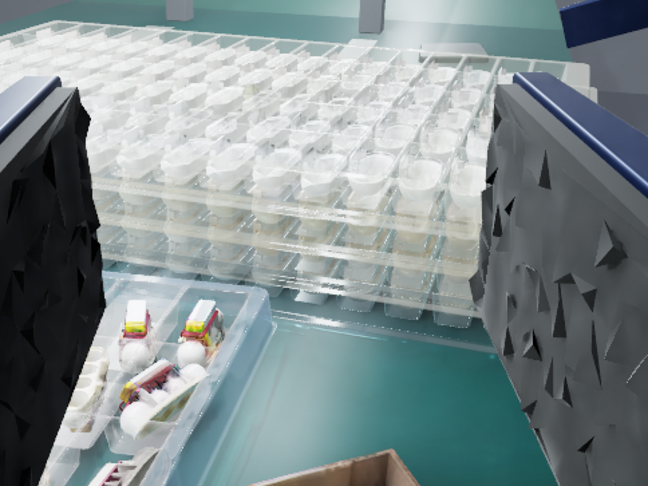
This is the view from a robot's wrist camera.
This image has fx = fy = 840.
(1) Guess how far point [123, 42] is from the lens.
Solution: approximately 33.8 inches
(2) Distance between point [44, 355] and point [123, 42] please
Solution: approximately 32.9 inches
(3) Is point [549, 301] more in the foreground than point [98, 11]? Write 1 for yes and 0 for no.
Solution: 1
